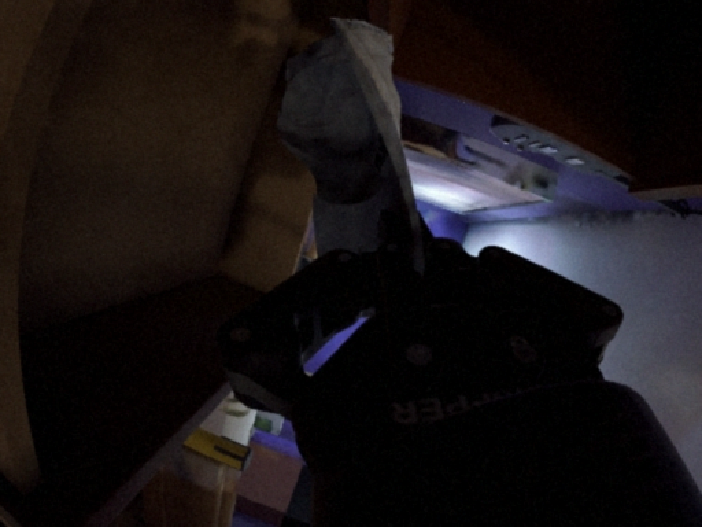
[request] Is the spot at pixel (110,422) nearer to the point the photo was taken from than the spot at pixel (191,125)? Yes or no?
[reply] yes
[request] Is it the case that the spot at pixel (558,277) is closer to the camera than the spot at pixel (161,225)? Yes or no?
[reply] yes
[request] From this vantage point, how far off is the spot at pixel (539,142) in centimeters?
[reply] 85.2 cm
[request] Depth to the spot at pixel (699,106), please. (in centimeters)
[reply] 21.3 cm
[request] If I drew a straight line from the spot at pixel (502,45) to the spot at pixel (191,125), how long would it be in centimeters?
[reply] 36.1 cm
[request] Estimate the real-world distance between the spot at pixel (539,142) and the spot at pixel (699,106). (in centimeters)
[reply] 68.1 cm
